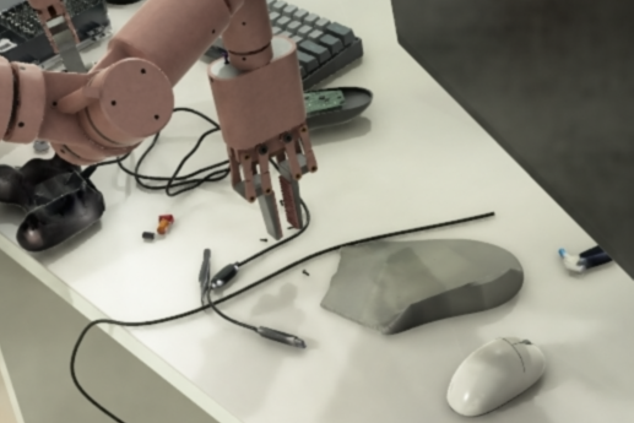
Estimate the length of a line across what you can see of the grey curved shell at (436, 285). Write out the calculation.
Physical size: about 19.5 cm
Edge pixels: (327, 291), (523, 281)
Size in the image = sqrt((523 - 327)^2 + (291 - 281)^2) = 196 px
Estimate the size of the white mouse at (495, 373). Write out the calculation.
Physical size: about 9.8 cm
Edge pixels: (449, 405), (537, 346)
Size in the image = sqrt((537 - 449)^2 + (405 - 346)^2) = 106 px
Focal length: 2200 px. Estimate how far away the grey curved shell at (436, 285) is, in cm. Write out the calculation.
Depth = focal length * physical size / size in the image = 2200 * 19.5 / 196 = 218.9 cm
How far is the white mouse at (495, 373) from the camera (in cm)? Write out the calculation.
Depth = focal length * physical size / size in the image = 2200 * 9.8 / 106 = 203.4 cm
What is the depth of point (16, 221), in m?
2.39
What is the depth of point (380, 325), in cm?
211.2
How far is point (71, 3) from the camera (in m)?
2.68
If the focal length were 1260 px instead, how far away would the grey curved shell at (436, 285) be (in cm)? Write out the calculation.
Depth = focal length * physical size / size in the image = 1260 * 19.5 / 196 = 125.4 cm
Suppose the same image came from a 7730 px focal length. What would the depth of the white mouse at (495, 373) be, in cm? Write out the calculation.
Depth = focal length * physical size / size in the image = 7730 * 9.8 / 106 = 714.7 cm
